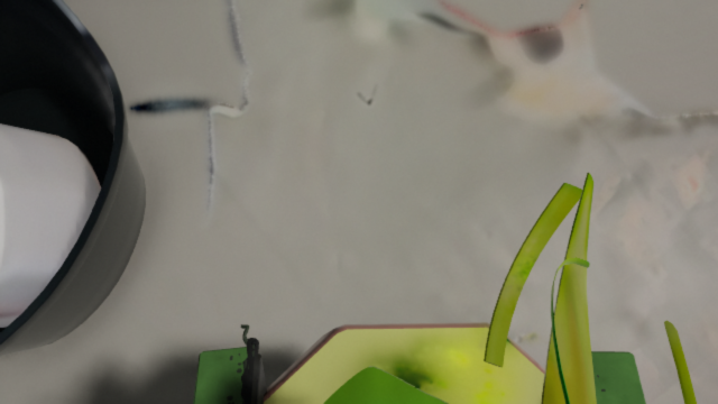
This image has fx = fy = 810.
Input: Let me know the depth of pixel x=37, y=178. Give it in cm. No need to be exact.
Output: It's about 22cm away.
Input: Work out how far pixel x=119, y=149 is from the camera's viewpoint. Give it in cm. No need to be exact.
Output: 18cm from the camera.
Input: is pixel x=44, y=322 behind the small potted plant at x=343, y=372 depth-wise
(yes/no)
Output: Yes
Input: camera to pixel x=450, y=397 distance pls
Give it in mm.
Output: It's about 108mm away.
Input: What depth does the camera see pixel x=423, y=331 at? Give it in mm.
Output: Roughly 109mm.
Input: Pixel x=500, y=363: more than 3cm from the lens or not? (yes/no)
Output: Yes
